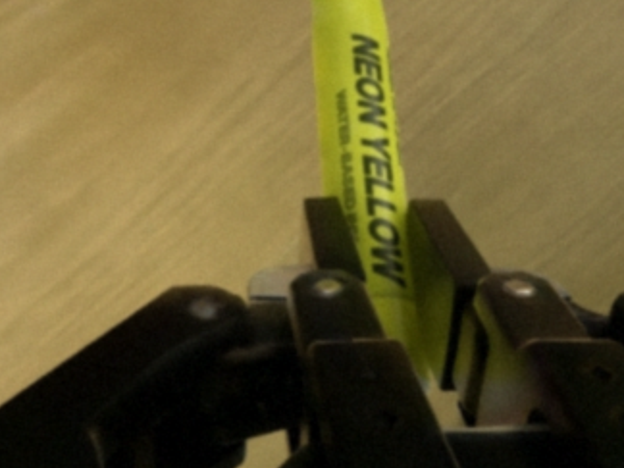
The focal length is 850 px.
Would you say the surface at (4, 388) is behind the surface at (135, 409), depth-wise, from the camera's view? yep
Is the surface at (499, 10) nearer than 50 centimeters to the camera or not? yep
Where along the depth axis is the surface at (26, 447), counting from the camera? Answer in cm. 8.8 centimeters
Depth estimate for the surface at (572, 47), please. Answer in cm. 33.8 centimeters
What depth would a depth sensor at the camera report for the surface at (164, 79)? Answer in cm. 28.9 centimeters
I want to know how far the surface at (162, 247) is from the camera. Answer in cm. 28.0 centimeters
